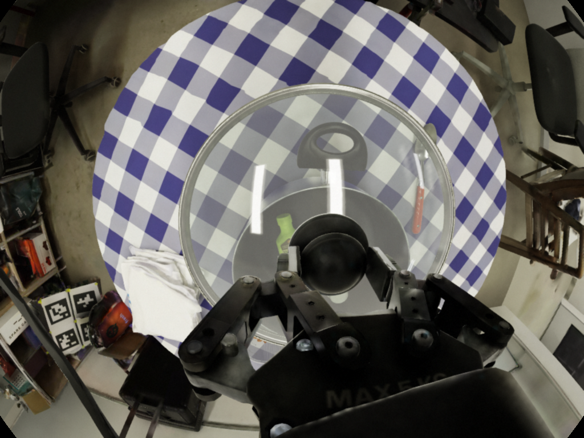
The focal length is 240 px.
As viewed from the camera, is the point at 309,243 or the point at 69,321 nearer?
the point at 309,243

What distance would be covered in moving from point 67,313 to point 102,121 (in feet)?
4.092

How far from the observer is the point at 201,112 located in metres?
0.338

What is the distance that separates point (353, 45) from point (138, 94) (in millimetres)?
367

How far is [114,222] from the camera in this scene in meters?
0.391

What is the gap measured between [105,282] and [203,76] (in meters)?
1.623

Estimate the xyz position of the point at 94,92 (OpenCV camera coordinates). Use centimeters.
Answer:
(-109.6, -70.2, 90.2)

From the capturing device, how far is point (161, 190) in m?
0.375

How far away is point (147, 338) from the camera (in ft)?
4.152

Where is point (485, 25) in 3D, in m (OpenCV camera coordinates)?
(0.393, -0.392, 0.264)

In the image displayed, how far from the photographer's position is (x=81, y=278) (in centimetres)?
127.2

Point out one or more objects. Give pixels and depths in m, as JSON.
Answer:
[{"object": "desk chair", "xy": [36, 117], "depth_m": 0.520}, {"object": "office chair", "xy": [546, 114], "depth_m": 0.508}, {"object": "wooden armchair", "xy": [561, 204], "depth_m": 0.643}]

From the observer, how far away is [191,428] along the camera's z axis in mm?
856

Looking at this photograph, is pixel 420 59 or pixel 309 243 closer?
pixel 309 243

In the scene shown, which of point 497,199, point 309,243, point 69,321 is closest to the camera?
point 309,243

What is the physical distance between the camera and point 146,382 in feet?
2.986

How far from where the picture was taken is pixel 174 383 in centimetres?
95.1

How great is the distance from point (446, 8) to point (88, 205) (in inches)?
69.62
